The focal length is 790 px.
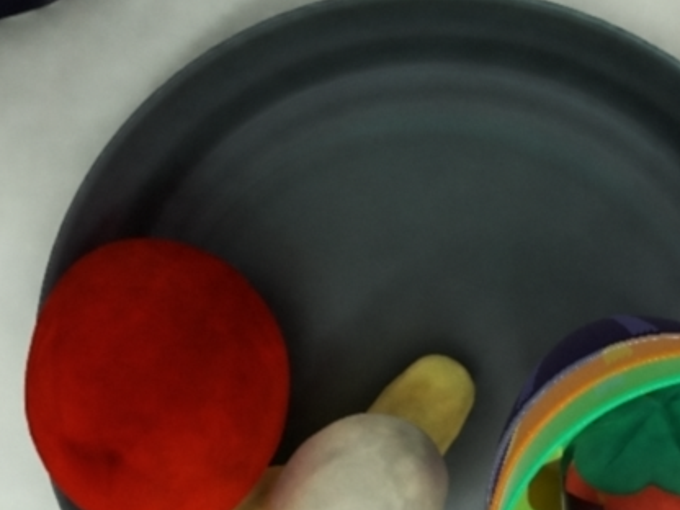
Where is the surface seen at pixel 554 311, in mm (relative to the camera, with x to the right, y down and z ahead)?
(64, 17, 231)

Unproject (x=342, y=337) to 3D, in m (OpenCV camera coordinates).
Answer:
(0.001, 0.025, 0.246)

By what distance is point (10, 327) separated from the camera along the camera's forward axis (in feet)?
0.920

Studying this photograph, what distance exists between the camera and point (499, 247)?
9.13 inches

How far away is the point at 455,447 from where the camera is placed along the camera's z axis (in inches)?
9.61

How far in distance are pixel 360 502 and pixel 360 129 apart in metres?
0.109

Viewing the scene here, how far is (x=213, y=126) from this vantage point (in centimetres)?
23.9

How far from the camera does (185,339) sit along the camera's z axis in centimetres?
19.1

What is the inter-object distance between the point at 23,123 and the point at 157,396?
0.446 feet

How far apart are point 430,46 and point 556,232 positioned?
0.066 metres

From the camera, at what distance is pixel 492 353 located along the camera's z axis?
23.7 centimetres

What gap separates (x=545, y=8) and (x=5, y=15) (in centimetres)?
16.7

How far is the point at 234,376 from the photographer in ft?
0.654

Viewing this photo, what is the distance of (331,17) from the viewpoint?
0.205 m
